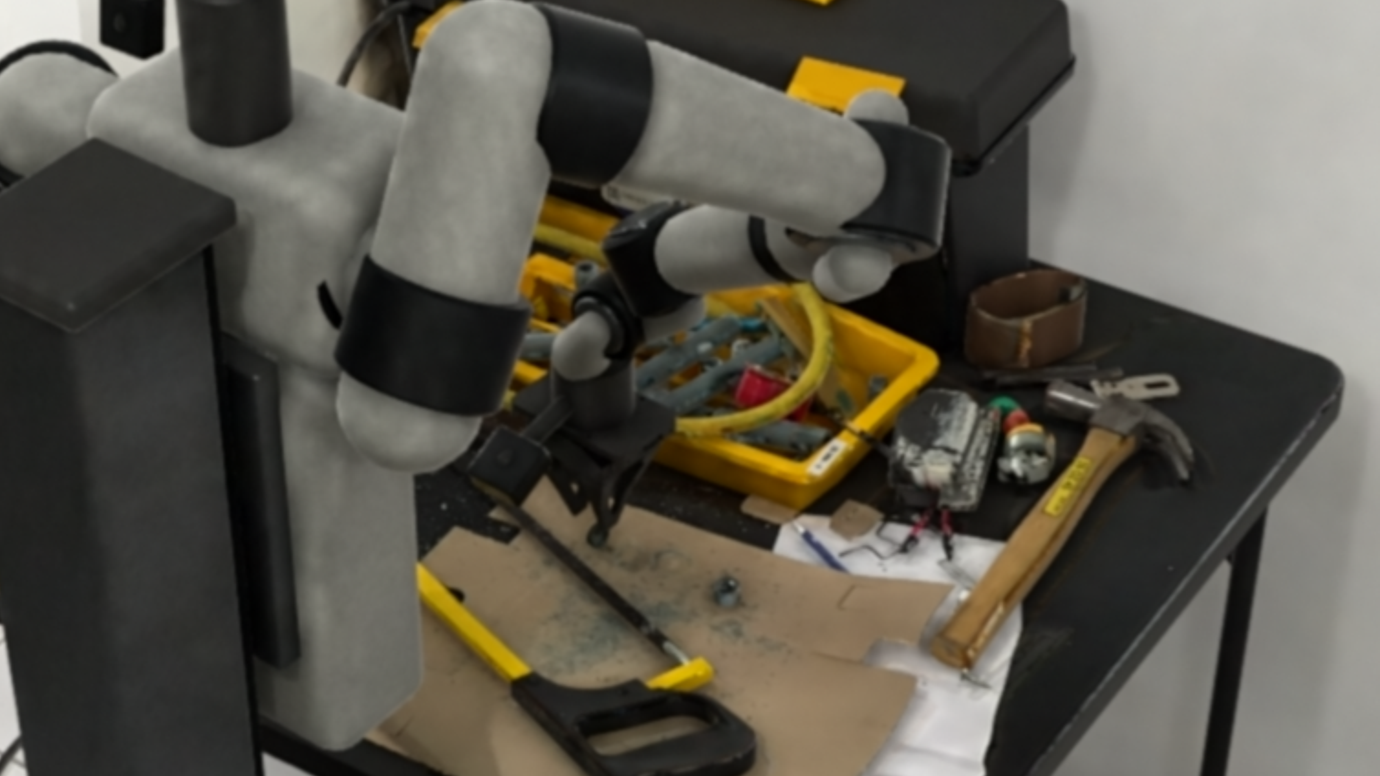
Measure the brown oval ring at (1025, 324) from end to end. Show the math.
Real size ≈ 8.9 cm
Edges: (966, 324), (1083, 313)
Size in pixels = √((1083 - 966)² + (324 - 313)²) = 118 px
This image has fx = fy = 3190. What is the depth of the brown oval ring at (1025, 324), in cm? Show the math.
Depth = focal length × real size / size in pixels = 3190 × 8.9 / 118 = 240.6 cm
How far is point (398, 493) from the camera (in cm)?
187.3
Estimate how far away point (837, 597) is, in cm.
221.4
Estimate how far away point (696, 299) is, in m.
2.067
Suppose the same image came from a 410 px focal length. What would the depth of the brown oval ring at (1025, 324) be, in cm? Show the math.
Depth = focal length × real size / size in pixels = 410 × 8.9 / 118 = 30.9 cm
